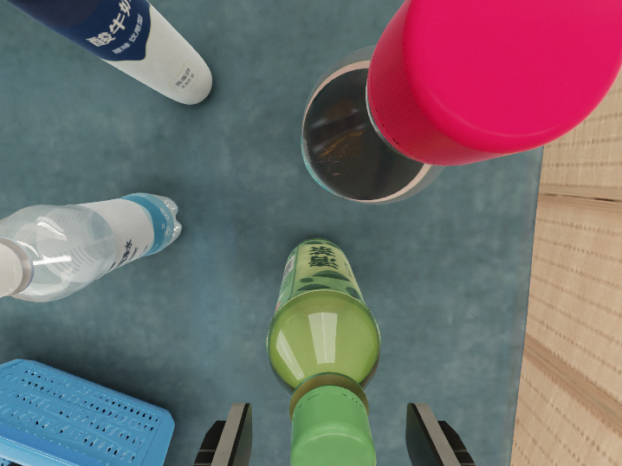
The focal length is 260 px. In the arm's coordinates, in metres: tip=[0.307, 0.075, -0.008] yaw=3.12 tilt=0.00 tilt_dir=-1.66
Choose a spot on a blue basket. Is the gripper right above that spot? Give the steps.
Blue basket: at (90, 465)
Spot straight below the gripper: (328, 416)
Gap right in the picture ≈ -0.182 m
Gap up in the picture ≈ -0.131 m
Picture right, in the arm's axes = (cos(yaw), sin(yaw)) = (cos(3.12), sin(3.12)) = (-1.000, 0.022)
Picture up, in the arm's axes = (-sin(yaw), cos(yaw)) = (-0.022, -1.000)
Move = gap right · picture right + gap up · picture up = -0.182 · (-1.000, 0.022) + (-0.131) · (-0.022, -1.000) = (0.185, 0.127) m
Target = tip + move = (0.307, 0.075) + (0.185, 0.127) = (0.492, 0.202) m
Distance to move = √(0.185² + 0.127²) = 0.224 m
Lined up (within 0.02 m)? 0.224 ≥ 0.02, so no
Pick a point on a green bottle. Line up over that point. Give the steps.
Green bottle: at (314, 317)
Spot straight below the gripper: (328, 416)
Gap right in the picture ≈ -0.006 m
Gap up in the picture ≈ 0.025 m
Picture right, in the arm's axes = (cos(yaw), sin(yaw)) = (cos(3.12), sin(3.12)) = (-1.000, 0.022)
Picture up, in the arm's axes = (-sin(yaw), cos(yaw)) = (-0.022, -1.000)
Move = gap right · picture right + gap up · picture up = -0.006 · (-1.000, 0.022) + 0.025 · (-0.022, -1.000) = (0.005, -0.025) m
Target = tip + move = (0.307, 0.075) + (0.005, -0.025) = (0.312, 0.050) m
Distance to move = √(0.005² + (-0.025)²) = 0.025 m
Lined up before moving (within 0.02 m)? 0.025 ≥ 0.02, so no
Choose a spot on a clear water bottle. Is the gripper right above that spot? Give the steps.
Clear water bottle: at (74, 231)
Spot straight below the gripper: (328, 416)
Gap right in the picture ≈ -0.148 m
Gap up in the picture ≈ 0.064 m
Picture right, in the arm's axes = (cos(yaw), sin(yaw)) = (cos(3.12), sin(3.12)) = (-1.000, 0.022)
Picture up, in the arm's axes = (-sin(yaw), cos(yaw)) = (-0.022, -1.000)
Move = gap right · picture right + gap up · picture up = -0.148 · (-1.000, 0.022) + 0.064 · (-0.022, -1.000) = (0.147, -0.067) m
Target = tip + move = (0.307, 0.075) + (0.147, -0.067) = (0.454, 0.008) m
Distance to move = √(0.147² + (-0.067)²) = 0.162 m
Lined up (within 0.02 m)? 0.162 ≥ 0.02, so no
